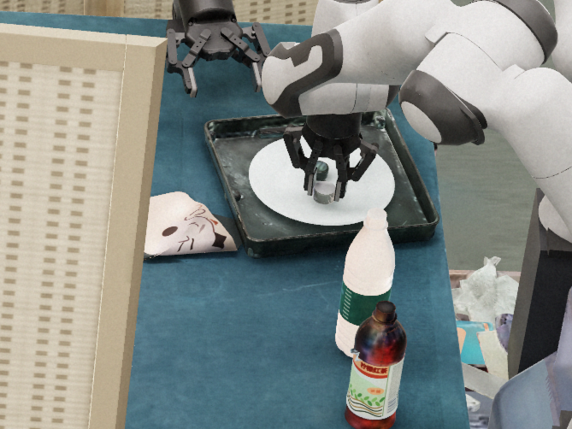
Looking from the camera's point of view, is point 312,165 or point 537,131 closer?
point 537,131

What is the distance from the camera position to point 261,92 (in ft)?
15.436

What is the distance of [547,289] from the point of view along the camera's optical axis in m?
4.530

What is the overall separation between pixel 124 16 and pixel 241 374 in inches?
38.69

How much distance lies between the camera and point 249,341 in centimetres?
427.6

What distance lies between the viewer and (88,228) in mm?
3246

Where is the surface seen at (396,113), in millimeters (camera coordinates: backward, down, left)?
(-4696, -148, -161)

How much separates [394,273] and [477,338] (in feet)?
1.897

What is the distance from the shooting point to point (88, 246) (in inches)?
128.41

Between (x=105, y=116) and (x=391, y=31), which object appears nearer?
(x=105, y=116)

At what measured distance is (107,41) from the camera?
3087mm

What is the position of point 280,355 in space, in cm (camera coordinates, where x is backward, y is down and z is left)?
(-426.0, 18.8, 0.7)

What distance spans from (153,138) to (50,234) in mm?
164

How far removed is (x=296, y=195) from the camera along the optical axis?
4.520 m

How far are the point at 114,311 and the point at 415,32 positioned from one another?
76.0cm

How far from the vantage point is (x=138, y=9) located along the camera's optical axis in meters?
5.036

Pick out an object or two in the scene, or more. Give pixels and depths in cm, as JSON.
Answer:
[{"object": "dark brown drink bottle", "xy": [382, 332], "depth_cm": 406.6}]

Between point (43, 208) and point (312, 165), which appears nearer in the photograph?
point (43, 208)
